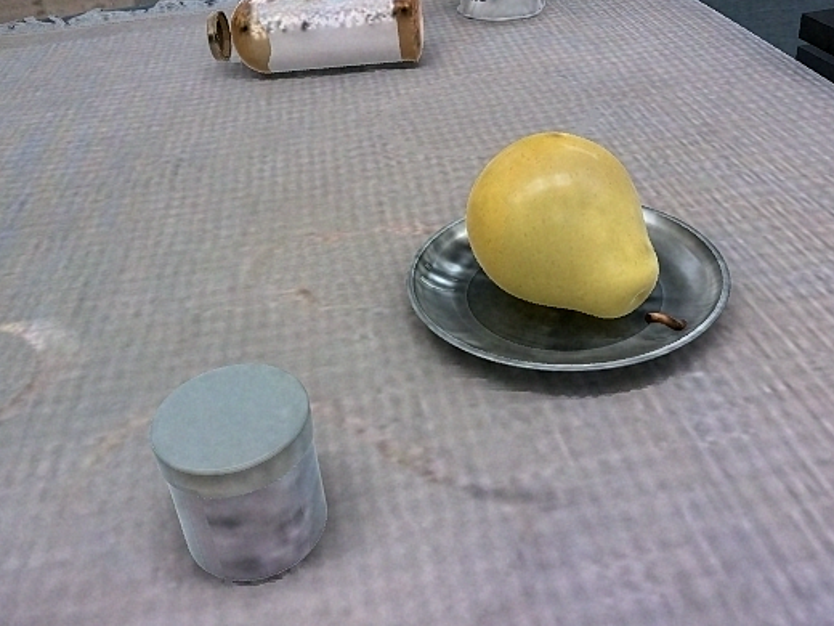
Measure how far the yellow pear located at (538, 225) and the amber drink bottle located at (323, 13) are from each other. 36.7 centimeters.
I'd like to know the width of the yellow pear. 7.1 centimeters.
Range to the yellow pear? 34.5 centimeters.
The small round container located at (268, 516) or the amber drink bottle located at (323, 13), farther from camera? The amber drink bottle.
